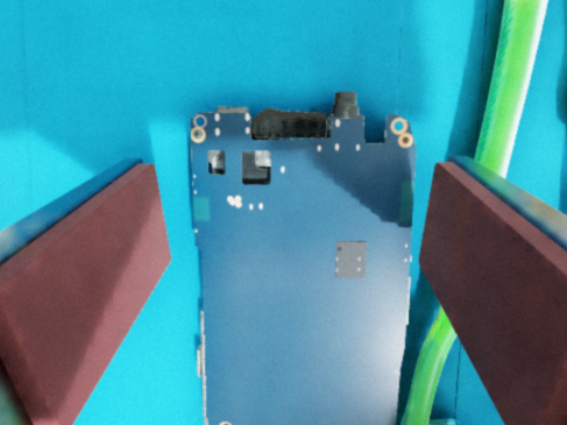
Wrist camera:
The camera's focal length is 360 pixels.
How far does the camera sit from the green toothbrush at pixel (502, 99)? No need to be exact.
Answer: Somewhere near 8 cm.
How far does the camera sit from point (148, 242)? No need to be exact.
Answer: Somewhere near 7 cm.
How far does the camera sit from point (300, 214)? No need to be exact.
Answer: Somewhere near 9 cm.
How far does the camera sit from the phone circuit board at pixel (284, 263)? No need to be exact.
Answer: Somewhere near 9 cm.
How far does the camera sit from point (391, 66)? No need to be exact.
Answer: Somewhere near 9 cm.
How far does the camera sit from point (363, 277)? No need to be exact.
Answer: Somewhere near 9 cm.
